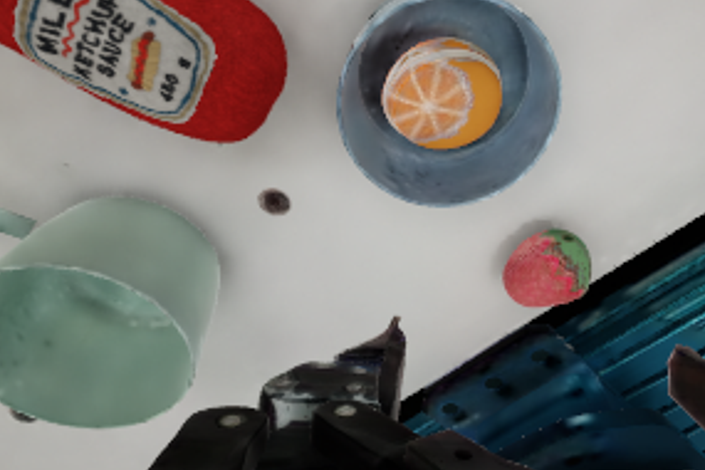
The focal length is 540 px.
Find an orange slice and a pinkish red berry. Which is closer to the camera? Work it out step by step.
Orange slice: pixel (451, 107), depth ~ 27.7 cm
Pinkish red berry: pixel (555, 280), depth ~ 34.2 cm
Compare the depths: 27.7 < 34.2
Closer to the camera: orange slice
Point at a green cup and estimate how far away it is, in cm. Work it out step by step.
Location: (102, 350)
Endpoints: (61, 213), (68, 425)
Size in pixels = sqrt((68 - 61)**2 + (425 - 213)**2) = 212 px
True size ~ 13.0 cm
Distance = focal length * true size / size in pixels = 540 * 13.0 / 212 = 33.1 cm
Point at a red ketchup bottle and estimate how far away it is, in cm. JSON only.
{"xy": [75, 25], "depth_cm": 22.2}
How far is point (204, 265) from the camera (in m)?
0.335
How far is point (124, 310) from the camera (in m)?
0.386
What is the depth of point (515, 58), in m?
0.308
